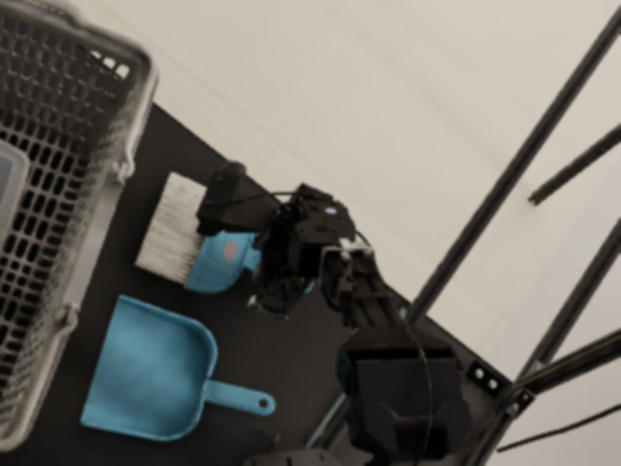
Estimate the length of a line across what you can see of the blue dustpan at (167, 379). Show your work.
Actual size: about 20.7 cm
Opposite edges: (98, 359), (272, 411)
Size in pixels = sqrt((272 - 98)^2 + (411 - 359)^2) = 182 px
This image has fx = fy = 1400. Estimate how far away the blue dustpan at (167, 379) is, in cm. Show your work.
Depth = focal length * actual size / size in pixels = 1400 * 20.7 / 182 = 159.2 cm
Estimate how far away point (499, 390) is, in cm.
167.5
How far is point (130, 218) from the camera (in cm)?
168.1
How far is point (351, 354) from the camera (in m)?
1.205
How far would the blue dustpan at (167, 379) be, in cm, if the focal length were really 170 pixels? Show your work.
Depth = focal length * actual size / size in pixels = 170 * 20.7 / 182 = 19.3 cm
